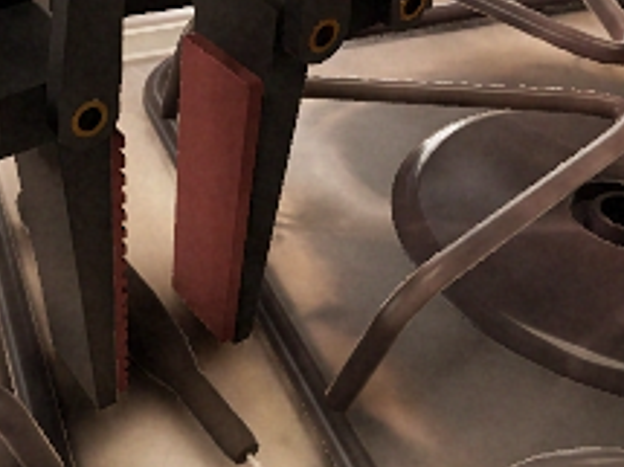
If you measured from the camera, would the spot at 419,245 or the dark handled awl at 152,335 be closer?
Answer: the dark handled awl at 152,335
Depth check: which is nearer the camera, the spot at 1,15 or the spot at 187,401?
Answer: the spot at 1,15
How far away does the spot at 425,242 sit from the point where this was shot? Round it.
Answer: 23 cm
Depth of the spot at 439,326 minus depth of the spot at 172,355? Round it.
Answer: 3 cm
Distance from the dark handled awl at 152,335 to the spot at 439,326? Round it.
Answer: 7 cm
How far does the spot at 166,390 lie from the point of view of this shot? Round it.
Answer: 19 cm
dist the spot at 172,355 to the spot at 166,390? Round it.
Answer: 1 cm
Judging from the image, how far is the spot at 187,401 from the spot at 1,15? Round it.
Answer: 9 cm
